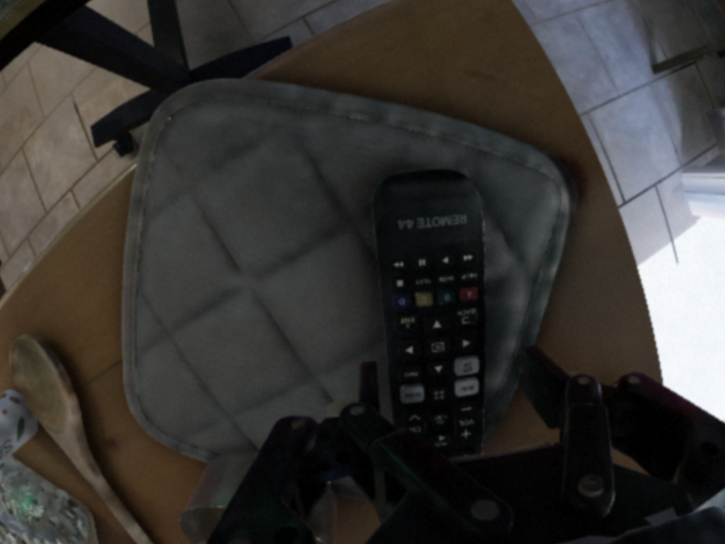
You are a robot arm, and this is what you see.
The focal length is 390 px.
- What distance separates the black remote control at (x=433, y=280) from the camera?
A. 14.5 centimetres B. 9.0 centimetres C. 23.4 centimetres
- A
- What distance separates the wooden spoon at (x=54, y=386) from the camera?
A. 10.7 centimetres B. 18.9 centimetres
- B
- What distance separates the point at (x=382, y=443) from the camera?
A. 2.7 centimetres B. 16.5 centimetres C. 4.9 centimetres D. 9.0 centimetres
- D
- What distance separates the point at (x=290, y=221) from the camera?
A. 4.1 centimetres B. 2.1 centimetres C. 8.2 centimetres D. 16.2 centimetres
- D
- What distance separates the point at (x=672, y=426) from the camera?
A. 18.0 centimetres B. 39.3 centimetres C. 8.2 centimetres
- C
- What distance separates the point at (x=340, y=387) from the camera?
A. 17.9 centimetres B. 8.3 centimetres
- A
